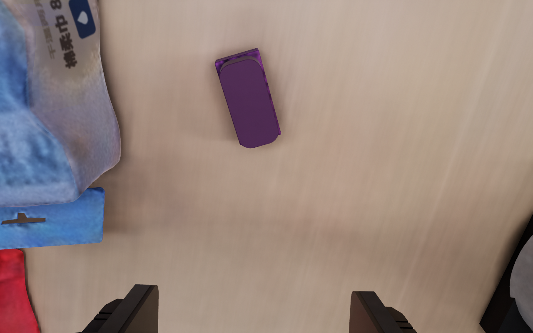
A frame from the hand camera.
the spot at pixel [61, 185] ahead of fingertips along the tool axis (cm) = 12.9
the purple block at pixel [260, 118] horizontal offset from tool tip (cm; positive means right) = 0.2
the spot at pixel [280, 272] L/R of the jaws = right
lateral correction for the spot at pixel [61, 185] (cm; count right as positive) = -11.9
